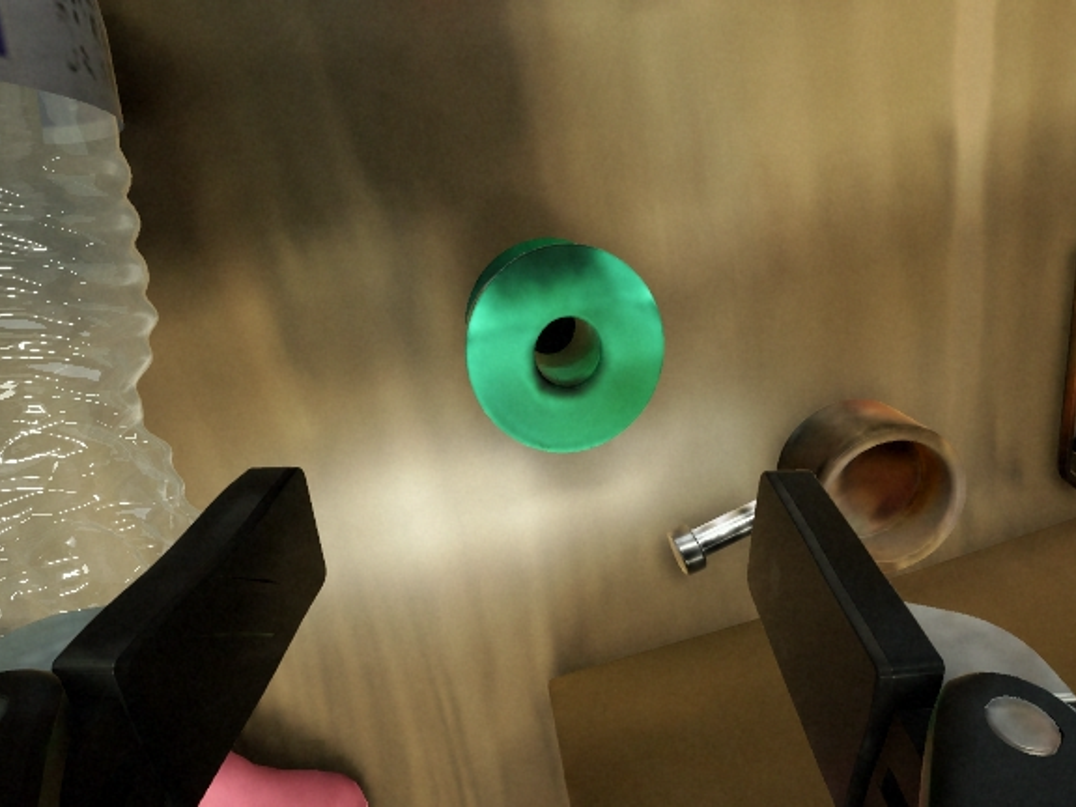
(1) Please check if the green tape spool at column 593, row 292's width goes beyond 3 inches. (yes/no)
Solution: no
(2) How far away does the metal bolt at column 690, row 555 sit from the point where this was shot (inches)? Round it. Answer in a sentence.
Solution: The camera is separated from the metal bolt at column 690, row 555 by 8 inches.
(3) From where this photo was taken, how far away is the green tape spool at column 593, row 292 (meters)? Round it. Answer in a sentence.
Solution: In camera coordinates, the green tape spool at column 593, row 292 has a depth of 0.14 meters.
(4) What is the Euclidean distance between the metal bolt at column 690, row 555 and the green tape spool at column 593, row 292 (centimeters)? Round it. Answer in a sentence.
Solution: The distance separating the metal bolt at column 690, row 555 and the green tape spool at column 593, row 292 is roughly 10 centimeters.
